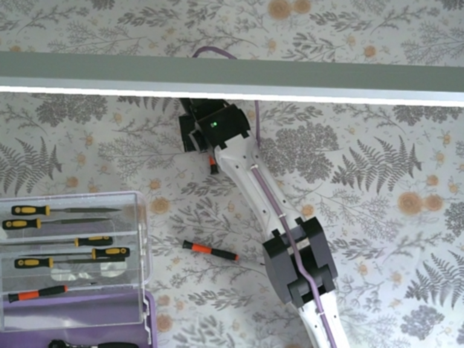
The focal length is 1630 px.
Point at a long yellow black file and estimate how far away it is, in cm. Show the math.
Location: (38, 211)
Endpoints: (11, 210), (121, 210)
Span in pixels = 121 − 11 = 110 px
True span ≈ 17.5 cm
Distance from the camera = focal length × true span / span in pixels = 1630 × 17.5 / 110 = 259.3 cm
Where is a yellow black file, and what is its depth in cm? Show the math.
Location: (93, 242)
Endpoints: (20, 243), (112, 241)
Span in pixels = √((112 − 20)² + (243 − 241)²) = 92 px
True span ≈ 14.7 cm
Distance from the camera = focal length × true span / span in pixels = 1630 × 14.7 / 92 = 260.4 cm
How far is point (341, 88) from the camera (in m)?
1.778
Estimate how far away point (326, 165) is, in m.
2.779
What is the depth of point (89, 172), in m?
2.754
